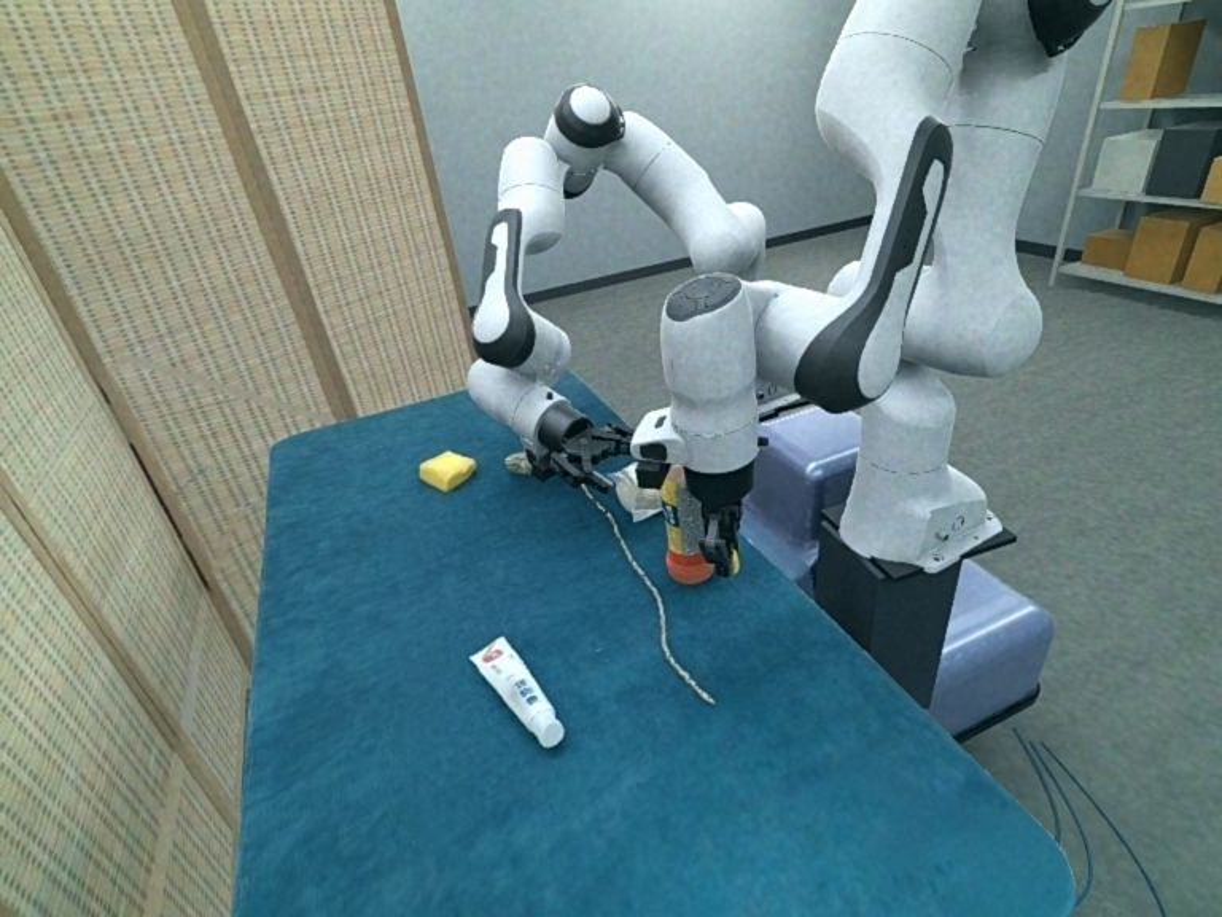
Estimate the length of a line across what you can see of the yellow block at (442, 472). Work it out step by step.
Real span ≈ 9.9 cm
Edge pixels: (425, 482), (472, 458)
Span in pixels = √((472 - 425)² + (482 - 458)²) = 53 px
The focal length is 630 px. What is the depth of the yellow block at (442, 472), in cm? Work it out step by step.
Depth = focal length · real span / span in pixels = 630 · 9.9 / 53 = 117.7 cm
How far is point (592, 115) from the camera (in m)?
1.016
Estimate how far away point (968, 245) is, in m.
0.674
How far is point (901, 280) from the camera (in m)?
0.544
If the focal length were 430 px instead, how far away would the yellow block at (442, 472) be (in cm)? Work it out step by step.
Depth = focal length · real span / span in pixels = 430 · 9.9 / 53 = 80.3 cm
